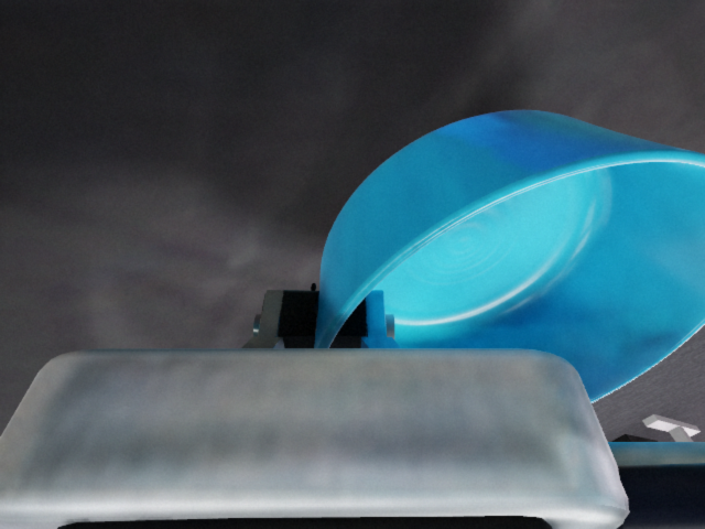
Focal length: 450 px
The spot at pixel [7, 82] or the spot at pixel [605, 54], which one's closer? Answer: the spot at pixel [7, 82]
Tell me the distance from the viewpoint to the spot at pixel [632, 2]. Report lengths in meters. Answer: 0.15 m
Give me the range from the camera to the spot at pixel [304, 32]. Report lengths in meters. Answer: 0.13 m
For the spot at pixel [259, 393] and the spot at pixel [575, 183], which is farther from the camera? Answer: the spot at pixel [575, 183]
